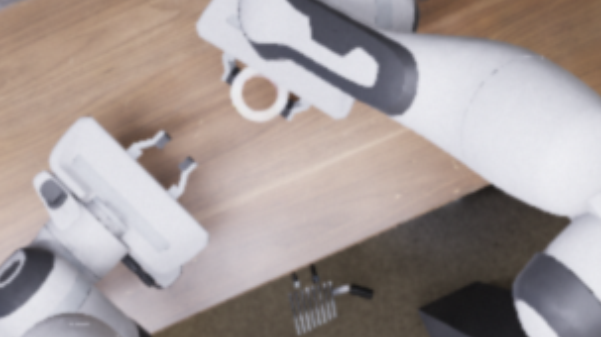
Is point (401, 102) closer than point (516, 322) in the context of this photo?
Yes

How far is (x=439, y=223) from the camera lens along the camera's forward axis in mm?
2288

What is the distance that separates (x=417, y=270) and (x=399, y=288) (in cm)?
5.3

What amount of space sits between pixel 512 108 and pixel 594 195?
0.297 feet

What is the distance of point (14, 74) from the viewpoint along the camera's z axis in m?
1.402

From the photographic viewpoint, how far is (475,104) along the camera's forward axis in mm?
858

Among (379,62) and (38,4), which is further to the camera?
(38,4)

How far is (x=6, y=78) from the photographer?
140.1 centimetres

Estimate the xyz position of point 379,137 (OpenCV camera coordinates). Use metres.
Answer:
(0.104, -0.040, 1.416)

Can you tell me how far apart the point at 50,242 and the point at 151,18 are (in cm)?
36.3

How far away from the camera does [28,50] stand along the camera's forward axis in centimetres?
140.4

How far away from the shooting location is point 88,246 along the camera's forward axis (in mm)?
1185

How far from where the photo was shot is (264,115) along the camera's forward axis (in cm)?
127.6

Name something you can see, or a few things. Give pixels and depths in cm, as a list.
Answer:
- white roll [282, 94]: 127.8 cm

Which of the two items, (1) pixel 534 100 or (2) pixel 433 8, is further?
(2) pixel 433 8

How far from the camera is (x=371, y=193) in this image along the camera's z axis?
1.411m

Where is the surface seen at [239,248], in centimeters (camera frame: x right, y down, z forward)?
(-7.9, 10.4, 140.1)

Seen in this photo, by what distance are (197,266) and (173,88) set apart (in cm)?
23.2
